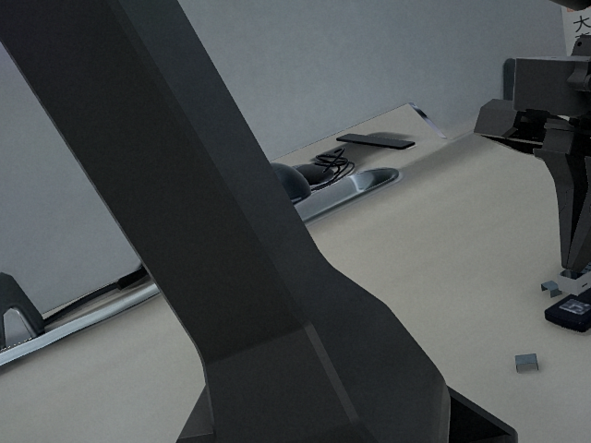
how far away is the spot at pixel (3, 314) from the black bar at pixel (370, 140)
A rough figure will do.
49 centimetres
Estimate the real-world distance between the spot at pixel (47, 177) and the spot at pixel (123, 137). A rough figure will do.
49 centimetres
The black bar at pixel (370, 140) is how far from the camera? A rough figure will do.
101 centimetres
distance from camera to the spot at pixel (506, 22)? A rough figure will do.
96 centimetres
